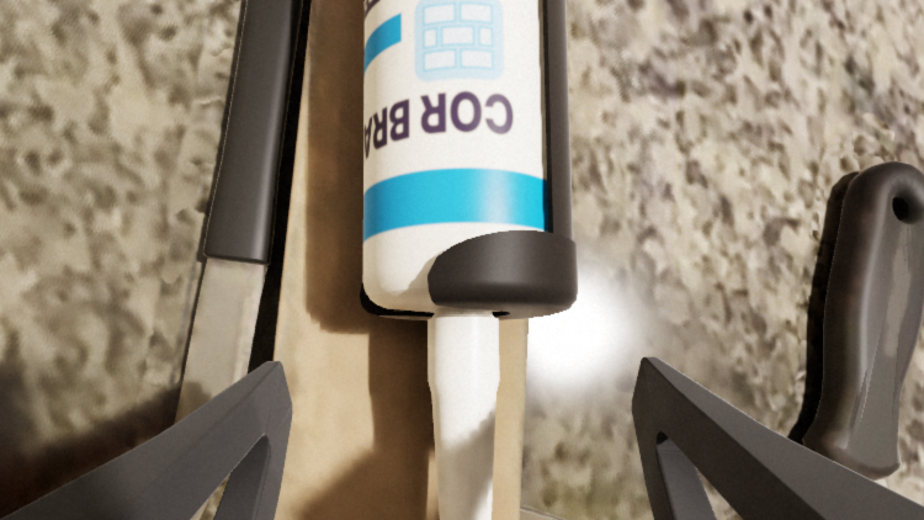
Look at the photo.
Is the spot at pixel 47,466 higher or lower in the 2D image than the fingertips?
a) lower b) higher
a)
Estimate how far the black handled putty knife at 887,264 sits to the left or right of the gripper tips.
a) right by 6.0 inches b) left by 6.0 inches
a)
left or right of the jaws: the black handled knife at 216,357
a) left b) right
a)
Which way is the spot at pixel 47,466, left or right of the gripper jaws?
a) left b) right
a)
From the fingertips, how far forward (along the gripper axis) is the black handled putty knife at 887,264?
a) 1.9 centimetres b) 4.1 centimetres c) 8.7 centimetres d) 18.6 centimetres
c)
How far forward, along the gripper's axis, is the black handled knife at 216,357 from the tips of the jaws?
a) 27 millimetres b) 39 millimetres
b)
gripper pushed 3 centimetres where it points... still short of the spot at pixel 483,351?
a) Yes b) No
b)
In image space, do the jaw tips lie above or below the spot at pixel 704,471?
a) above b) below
a)
